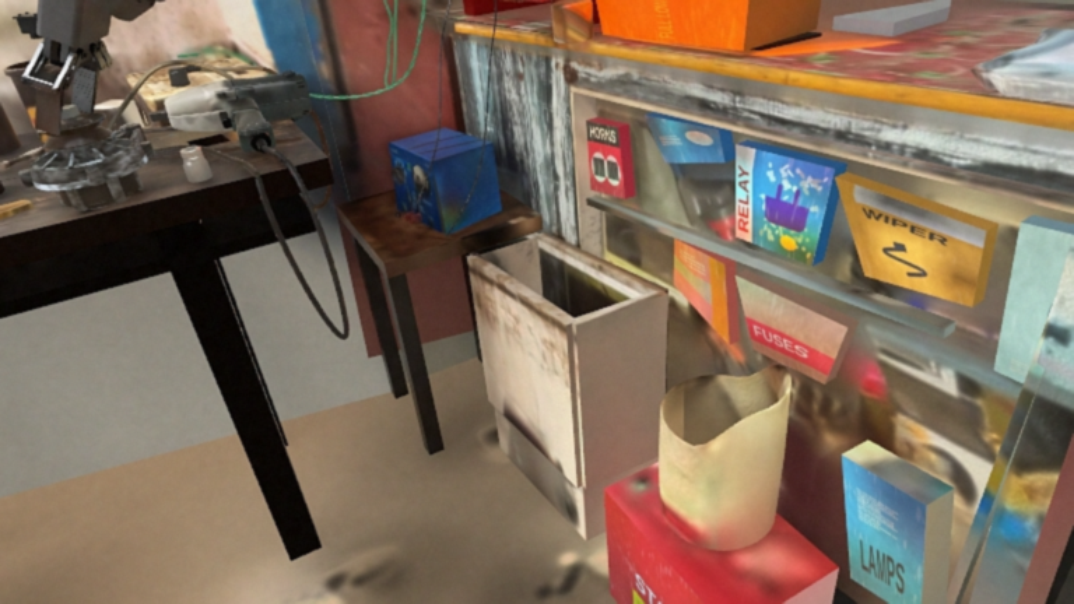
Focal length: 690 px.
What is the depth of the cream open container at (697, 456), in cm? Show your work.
True span ≈ 23.3 cm
Edges: (719, 550), (726, 376)
Span in the image = √((726 - 719)² + (550 - 376)²) = 174 px
Distance = focal length × true span / span in the image = 690 × 23.3 / 174 = 92.4 cm
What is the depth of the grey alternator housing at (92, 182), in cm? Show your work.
True span ≈ 7.4 cm
Edges: (80, 147), (101, 208)
Span in the image = √((101 - 80)² + (208 - 147)²) = 65 px
Distance = focal length × true span / span in the image = 690 × 7.4 / 65 = 78.6 cm
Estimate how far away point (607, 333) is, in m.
1.020
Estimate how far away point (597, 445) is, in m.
1.117
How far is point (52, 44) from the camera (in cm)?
74.2
